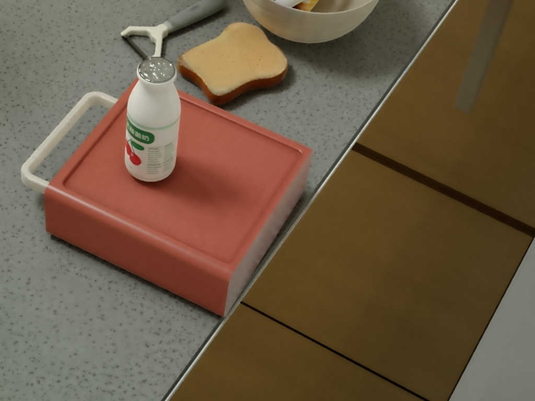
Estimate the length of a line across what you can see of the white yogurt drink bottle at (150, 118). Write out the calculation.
Real size ≈ 5.1 cm
Edges: (126, 118), (179, 120)
Size in pixels = √((179 − 126)² + (120 − 118)²) = 53 px
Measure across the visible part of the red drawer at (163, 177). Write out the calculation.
Real size ≈ 20.4 cm
Edges: (120, 267), (201, 99)
Size in pixels = √((201 − 120)² + (267 − 99)²) = 187 px
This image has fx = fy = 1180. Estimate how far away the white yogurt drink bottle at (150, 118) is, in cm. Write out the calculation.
Depth = focal length × real size / size in pixels = 1180 × 5.1 / 53 = 113.5 cm
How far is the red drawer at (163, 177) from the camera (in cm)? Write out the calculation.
Depth = focal length × real size / size in pixels = 1180 × 20.4 / 187 = 128.7 cm
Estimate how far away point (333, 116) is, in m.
1.389
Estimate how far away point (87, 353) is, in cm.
115.2
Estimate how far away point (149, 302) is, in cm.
119.7
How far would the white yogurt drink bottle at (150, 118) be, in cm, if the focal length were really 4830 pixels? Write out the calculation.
Depth = focal length × real size / size in pixels = 4830 × 5.1 / 53 = 464.8 cm
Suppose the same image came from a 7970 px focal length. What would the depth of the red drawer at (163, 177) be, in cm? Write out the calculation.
Depth = focal length × real size / size in pixels = 7970 × 20.4 / 187 = 869.5 cm
